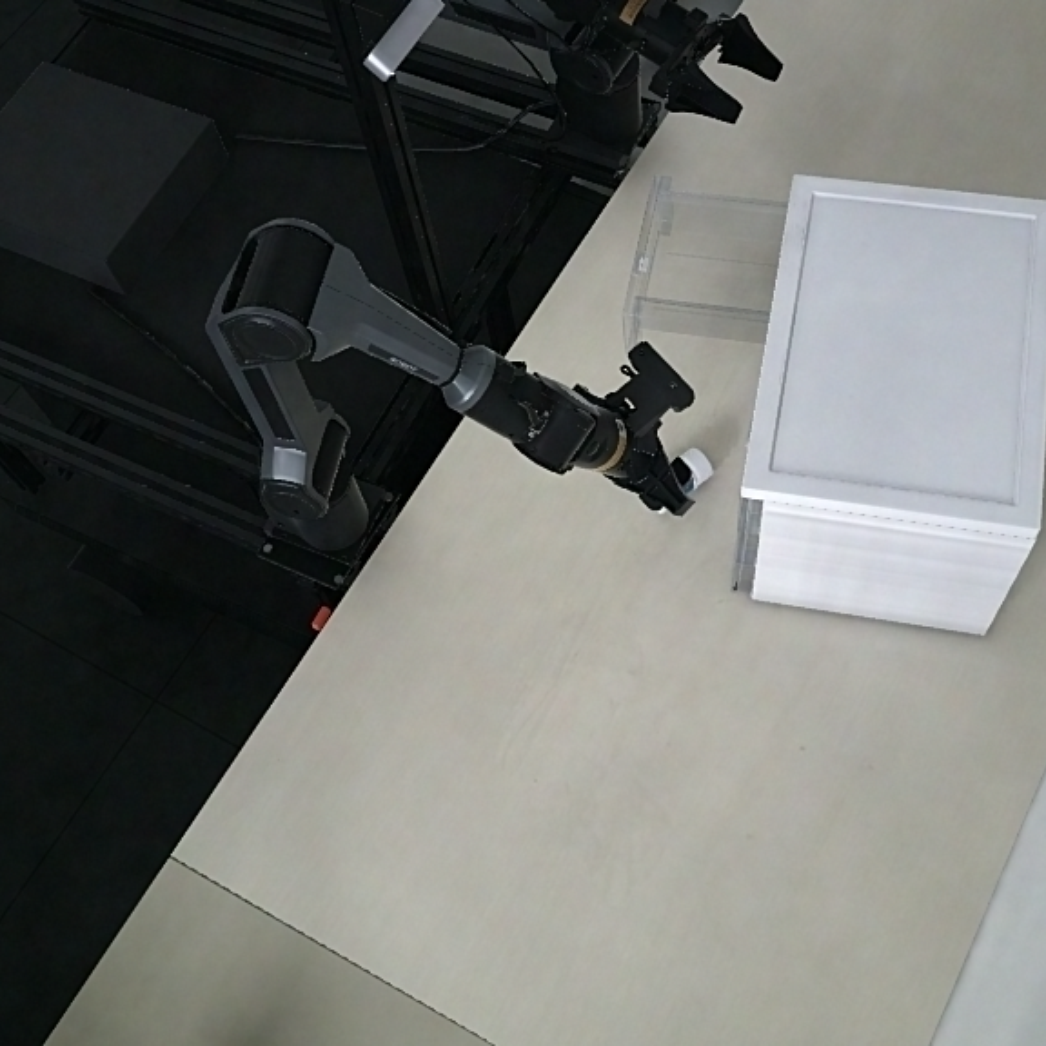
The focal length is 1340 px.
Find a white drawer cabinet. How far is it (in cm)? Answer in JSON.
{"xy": [921, 525], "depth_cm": 114.1}
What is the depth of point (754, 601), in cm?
135.1
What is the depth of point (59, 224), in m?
1.56
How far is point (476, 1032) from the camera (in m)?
1.19
